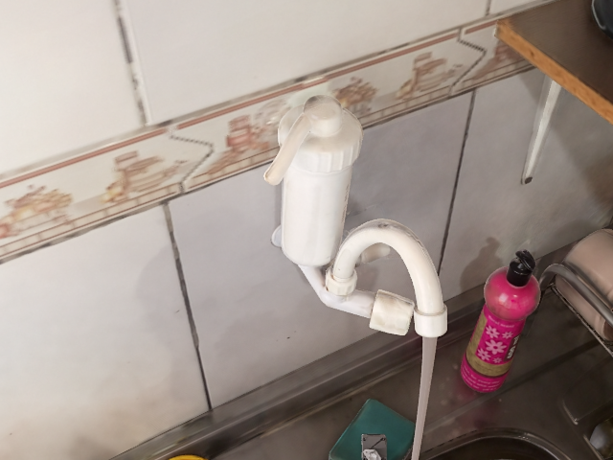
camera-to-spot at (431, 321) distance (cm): 52
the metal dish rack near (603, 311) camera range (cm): 86
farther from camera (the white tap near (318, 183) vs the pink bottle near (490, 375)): pink bottle
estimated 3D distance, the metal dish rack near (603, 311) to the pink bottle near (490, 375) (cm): 18
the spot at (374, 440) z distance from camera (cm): 73
